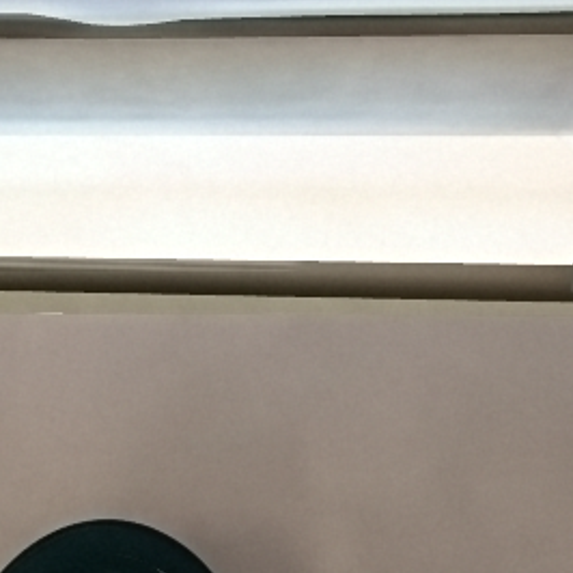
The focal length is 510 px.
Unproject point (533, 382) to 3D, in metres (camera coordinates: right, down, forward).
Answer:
(0.132, 0.057, 0.379)

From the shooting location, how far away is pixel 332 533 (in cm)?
28.9

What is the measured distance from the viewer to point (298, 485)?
29.8 cm

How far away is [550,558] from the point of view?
31.3cm

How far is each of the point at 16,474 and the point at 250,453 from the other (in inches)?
5.12

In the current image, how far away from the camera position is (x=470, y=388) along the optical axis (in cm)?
36.5

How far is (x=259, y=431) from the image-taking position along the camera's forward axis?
0.310m

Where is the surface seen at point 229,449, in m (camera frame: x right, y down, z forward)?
(-0.039, 0.092, 0.299)

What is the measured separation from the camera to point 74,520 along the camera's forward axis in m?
0.252

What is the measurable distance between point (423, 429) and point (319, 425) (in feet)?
0.190

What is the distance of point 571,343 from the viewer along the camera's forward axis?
1.331 ft

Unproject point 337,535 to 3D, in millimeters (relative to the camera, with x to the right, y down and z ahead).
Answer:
(15, 125, 289)

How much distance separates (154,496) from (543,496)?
0.203 m

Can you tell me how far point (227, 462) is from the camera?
0.294 metres

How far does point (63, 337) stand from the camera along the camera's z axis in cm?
31.1
